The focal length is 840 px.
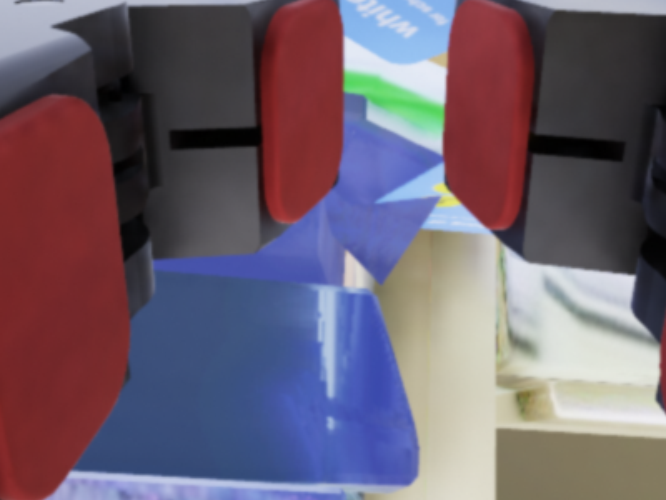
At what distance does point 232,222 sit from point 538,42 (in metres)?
0.052

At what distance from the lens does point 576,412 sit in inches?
14.47

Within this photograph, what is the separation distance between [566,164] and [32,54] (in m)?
0.075

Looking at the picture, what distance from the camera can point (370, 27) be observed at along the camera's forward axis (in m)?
0.188

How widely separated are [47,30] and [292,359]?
16.4 centimetres

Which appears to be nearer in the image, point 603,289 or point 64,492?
point 64,492

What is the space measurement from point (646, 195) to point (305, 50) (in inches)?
2.16

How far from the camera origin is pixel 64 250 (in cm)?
7.6

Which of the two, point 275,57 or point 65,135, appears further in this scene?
point 275,57

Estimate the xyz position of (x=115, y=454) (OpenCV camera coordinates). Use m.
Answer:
(-0.058, 0.055, 0.225)

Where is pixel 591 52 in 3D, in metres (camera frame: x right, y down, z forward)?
(0.035, -0.027, 0.114)

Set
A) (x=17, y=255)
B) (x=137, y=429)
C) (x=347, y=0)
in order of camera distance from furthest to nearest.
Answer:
(x=137, y=429) → (x=347, y=0) → (x=17, y=255)

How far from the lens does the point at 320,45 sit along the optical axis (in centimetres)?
13.5

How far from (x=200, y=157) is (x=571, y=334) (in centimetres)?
24.6

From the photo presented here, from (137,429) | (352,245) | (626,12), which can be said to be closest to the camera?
(626,12)

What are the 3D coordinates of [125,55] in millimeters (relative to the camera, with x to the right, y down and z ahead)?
(-26, -24, 106)

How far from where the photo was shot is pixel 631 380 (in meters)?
0.359

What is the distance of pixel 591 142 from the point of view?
12.4cm

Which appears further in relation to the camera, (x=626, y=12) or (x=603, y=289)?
(x=603, y=289)

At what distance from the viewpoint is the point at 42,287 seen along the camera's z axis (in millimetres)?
73

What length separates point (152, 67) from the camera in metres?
0.117

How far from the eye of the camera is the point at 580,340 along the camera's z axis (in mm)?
335
